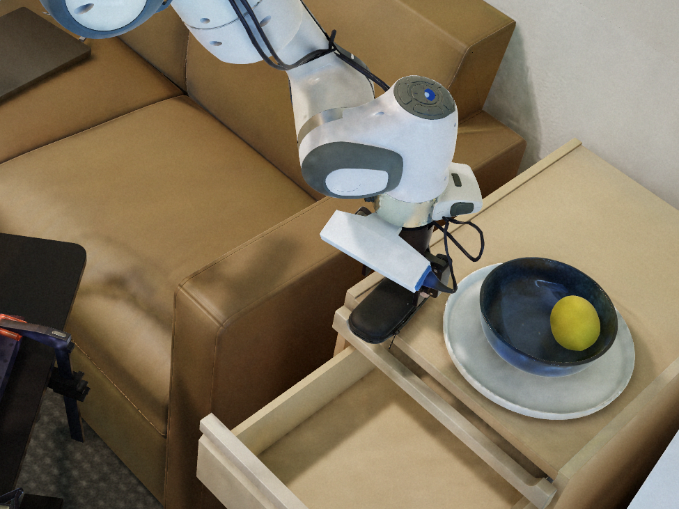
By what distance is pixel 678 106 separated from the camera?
166.1cm

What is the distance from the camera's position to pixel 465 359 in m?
1.436

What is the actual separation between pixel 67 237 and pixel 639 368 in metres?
0.998

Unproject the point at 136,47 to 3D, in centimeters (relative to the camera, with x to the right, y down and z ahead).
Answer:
(-43.8, -44.7, 231.2)

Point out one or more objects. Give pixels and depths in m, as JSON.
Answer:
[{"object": "laptop", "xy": [36, 47], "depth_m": 2.216}, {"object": "yellow lemon", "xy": [572, 331], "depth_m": 1.416}]

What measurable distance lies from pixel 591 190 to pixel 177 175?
0.779 meters

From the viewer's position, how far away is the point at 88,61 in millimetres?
2249

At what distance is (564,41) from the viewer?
176.0 cm

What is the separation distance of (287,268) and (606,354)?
46.5cm

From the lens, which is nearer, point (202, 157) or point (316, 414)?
point (316, 414)

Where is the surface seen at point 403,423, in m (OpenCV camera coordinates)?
(0.094, 0.248, 1.583)

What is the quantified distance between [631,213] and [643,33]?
278mm

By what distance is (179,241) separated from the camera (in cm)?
190.6

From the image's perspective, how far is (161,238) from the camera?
1.902 metres

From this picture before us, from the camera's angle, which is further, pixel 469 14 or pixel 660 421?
pixel 469 14

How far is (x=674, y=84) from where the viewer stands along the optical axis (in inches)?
64.87

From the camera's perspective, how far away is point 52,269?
1.447m

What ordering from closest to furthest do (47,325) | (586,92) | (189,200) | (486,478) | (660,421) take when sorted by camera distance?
1. (47,325)
2. (486,478)
3. (660,421)
4. (586,92)
5. (189,200)
